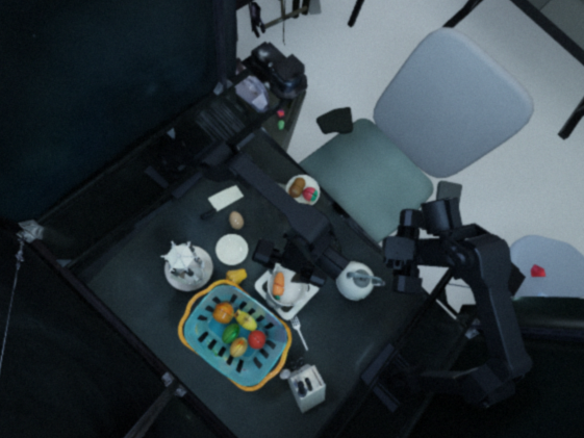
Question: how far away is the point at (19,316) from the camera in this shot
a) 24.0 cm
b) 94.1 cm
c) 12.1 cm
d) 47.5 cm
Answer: d

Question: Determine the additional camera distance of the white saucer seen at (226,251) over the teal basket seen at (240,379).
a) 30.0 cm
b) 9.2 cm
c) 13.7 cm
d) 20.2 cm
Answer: d

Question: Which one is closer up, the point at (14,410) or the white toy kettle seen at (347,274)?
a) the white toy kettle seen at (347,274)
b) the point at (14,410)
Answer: b

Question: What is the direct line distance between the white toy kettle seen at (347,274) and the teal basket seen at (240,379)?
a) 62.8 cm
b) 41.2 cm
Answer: b

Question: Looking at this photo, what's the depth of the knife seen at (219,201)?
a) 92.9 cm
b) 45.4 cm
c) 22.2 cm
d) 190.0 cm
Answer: a

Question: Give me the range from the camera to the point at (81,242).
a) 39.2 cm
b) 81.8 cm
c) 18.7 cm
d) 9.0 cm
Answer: b

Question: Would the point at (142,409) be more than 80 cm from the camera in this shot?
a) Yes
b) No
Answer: b

